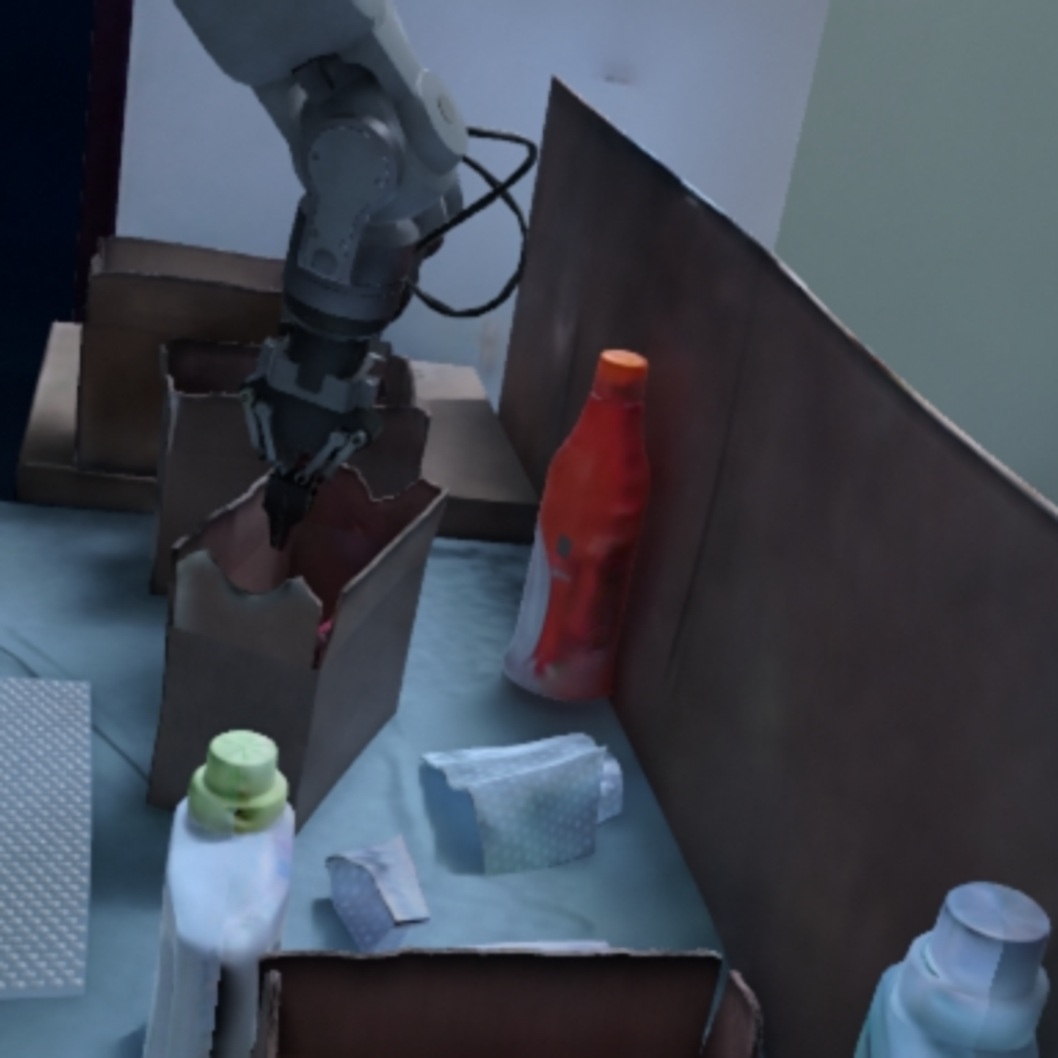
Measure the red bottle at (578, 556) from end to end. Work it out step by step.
Actual size ≈ 25.2 cm
Endpoints: (552, 696), (608, 402)
Size in pixels = √((608 − 552)² + (696 − 402)²) = 299 px
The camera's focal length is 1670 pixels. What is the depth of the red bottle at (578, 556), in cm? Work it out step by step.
Depth = focal length × actual size ÷ size in pixels = 1670 × 25.2 ÷ 299 = 140.7 cm
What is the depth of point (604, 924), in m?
1.124
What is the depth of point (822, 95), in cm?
290.7
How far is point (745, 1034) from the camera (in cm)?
75.5
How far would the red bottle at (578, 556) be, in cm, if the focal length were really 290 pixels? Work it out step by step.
Depth = focal length × actual size ÷ size in pixels = 290 × 25.2 ÷ 299 = 24.4 cm
